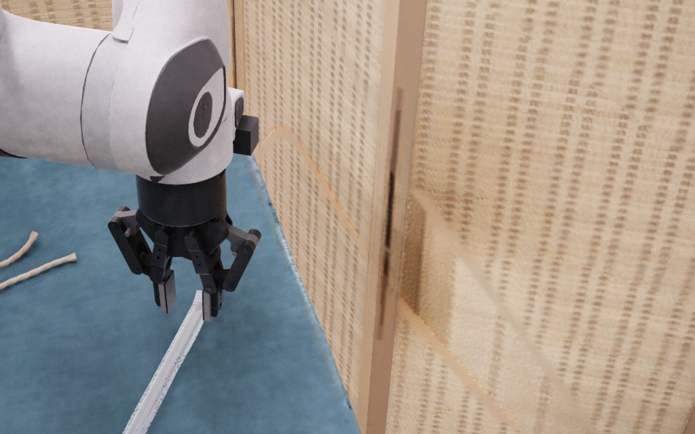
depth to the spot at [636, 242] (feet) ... 4.1
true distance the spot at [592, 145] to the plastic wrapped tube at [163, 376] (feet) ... 1.9
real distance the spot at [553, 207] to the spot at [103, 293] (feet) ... 1.9
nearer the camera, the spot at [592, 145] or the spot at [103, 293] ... spot at [103, 293]
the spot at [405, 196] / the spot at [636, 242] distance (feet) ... 1.0
